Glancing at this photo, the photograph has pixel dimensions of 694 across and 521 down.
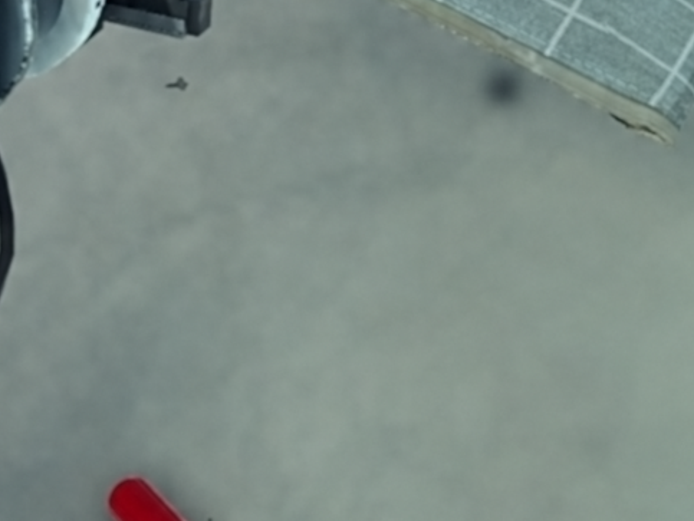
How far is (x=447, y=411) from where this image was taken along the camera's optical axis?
1.064 meters

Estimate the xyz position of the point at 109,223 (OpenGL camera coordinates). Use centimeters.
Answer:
(-8.4, 1.3, -112.2)

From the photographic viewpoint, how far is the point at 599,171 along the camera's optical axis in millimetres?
1124

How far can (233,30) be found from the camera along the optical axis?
3.854 ft

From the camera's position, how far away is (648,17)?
1.047 metres

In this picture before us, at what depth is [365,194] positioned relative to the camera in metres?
1.123

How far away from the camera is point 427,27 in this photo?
117.0cm

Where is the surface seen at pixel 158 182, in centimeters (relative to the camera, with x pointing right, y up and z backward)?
(-6.8, 2.8, -113.2)

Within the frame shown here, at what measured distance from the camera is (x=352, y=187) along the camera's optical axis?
112.6cm

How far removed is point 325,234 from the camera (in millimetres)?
1113

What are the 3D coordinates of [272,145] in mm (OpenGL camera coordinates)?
(-27, 41, -1140)

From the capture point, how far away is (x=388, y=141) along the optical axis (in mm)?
1138
